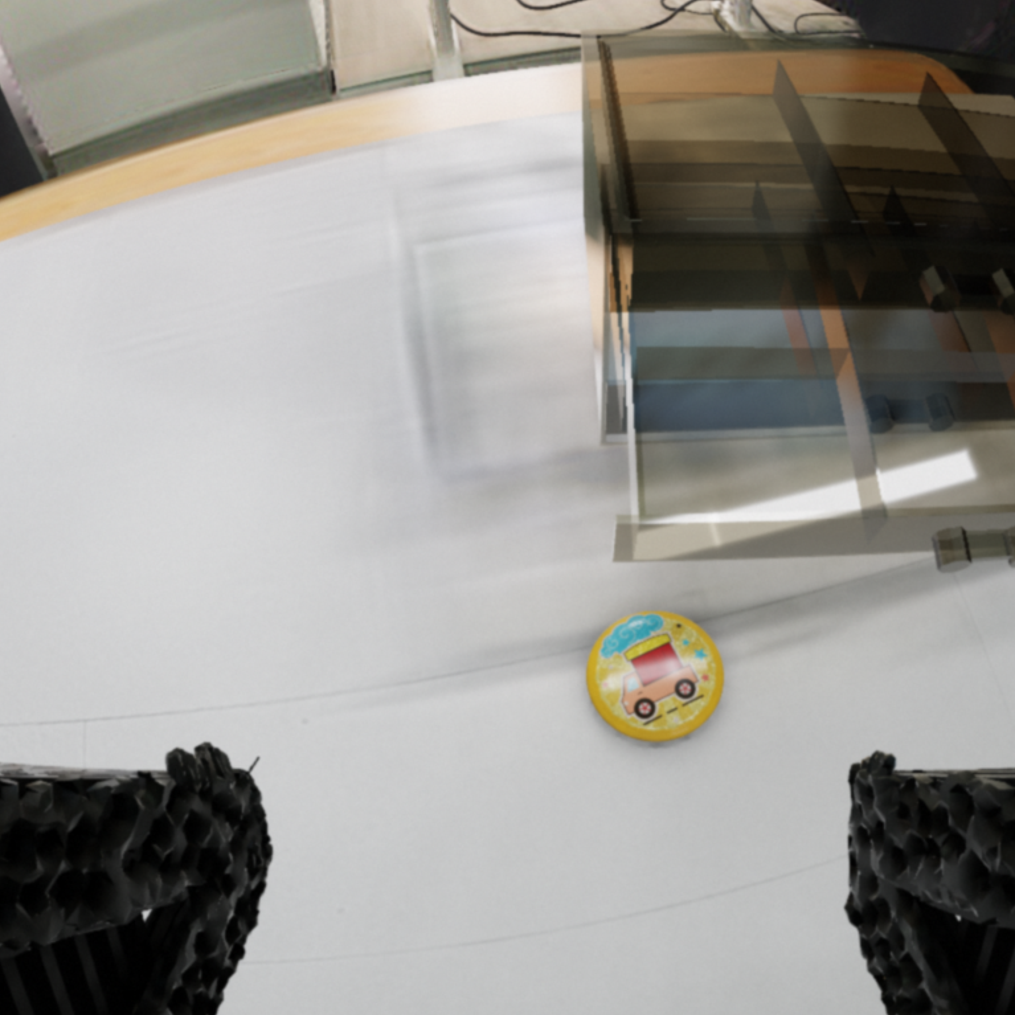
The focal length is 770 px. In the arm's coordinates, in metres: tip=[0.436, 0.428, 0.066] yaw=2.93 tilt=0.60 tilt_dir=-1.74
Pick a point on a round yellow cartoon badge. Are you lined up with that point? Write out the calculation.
Round yellow cartoon badge: at (649, 696)
Where the gripper would land if lowered vertically: (571, 878)
Gap right in the picture ≈ 0.024 m
Gap up in the picture ≈ 0.054 m
Picture right, in the arm's axes = (cos(yaw), sin(yaw)) = (cos(2.93), sin(2.93)) = (-0.978, 0.210)
Picture up, in the arm's axes = (-sin(yaw), cos(yaw)) = (-0.210, -0.978)
Move = gap right × picture right + gap up × picture up = 0.024 × (-0.978, 0.210) + 0.054 × (-0.210, -0.978) = (-0.035, -0.048) m
New position = tip + move = (0.436, 0.428) + (-0.035, -0.048) = (0.401, 0.380) m
Distance to move = √((-0.035)² + (-0.048)²) = 0.059 m
Lined up (within 0.02 m)? 0.059 ≥ 0.02, so no
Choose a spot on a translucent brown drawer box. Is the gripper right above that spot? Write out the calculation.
Translucent brown drawer box: at (817, 265)
Where the gripper would land if lowered vertically: (571, 878)
Gap right in the picture ≈ 0.075 m
Gap up in the picture ≈ 0.153 m
Picture right, in the arm's axes = (cos(yaw), sin(yaw)) = (cos(2.93), sin(2.93)) = (-0.978, 0.210)
Picture up, in the arm's axes = (-sin(yaw), cos(yaw)) = (-0.210, -0.978)
Move = gap right × picture right + gap up × picture up = 0.075 × (-0.978, 0.210) + 0.153 × (-0.210, -0.978) = (-0.105, -0.134) m
New position = tip + move = (0.436, 0.428) + (-0.105, -0.134) = (0.331, 0.294) m
Distance to move = √((-0.105)² + (-0.134)²) = 0.170 m
Lined up (within 0.02 m)? 0.170 ≥ 0.02, so no
